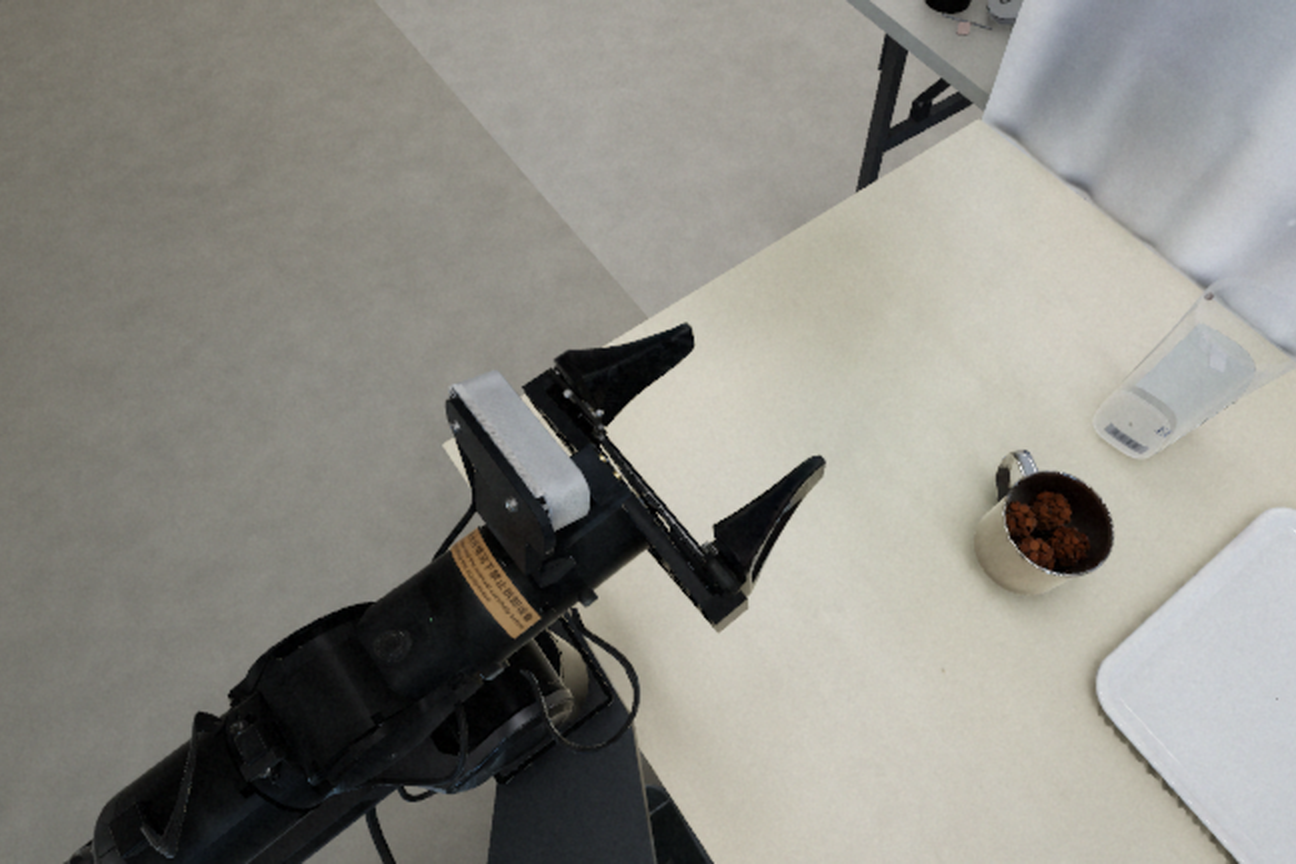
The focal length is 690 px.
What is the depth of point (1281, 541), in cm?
58.9
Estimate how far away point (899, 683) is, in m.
0.544
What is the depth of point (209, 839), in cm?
26.9
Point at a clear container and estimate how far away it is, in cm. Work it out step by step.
Pixel: (1191, 361)
Opposite edges: (1132, 457), (1283, 294)
Apparent span = √((1283 - 1132)² + (457 - 294)²) = 222 px
Physical span ≈ 17.3 cm
Depth = focal length × physical span / apparent span = 690 × 17.3 / 222 = 53.8 cm
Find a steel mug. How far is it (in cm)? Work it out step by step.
Pixel: (1101, 525)
Opposite edges: (1010, 591), (1072, 476)
Apparent span = √((1072 - 1010)² + (591 - 476)²) = 131 px
Physical span ≈ 10.7 cm
Depth = focal length × physical span / apparent span = 690 × 10.7 / 131 = 56.4 cm
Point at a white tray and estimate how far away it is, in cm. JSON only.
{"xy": [1257, 671], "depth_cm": 54.4}
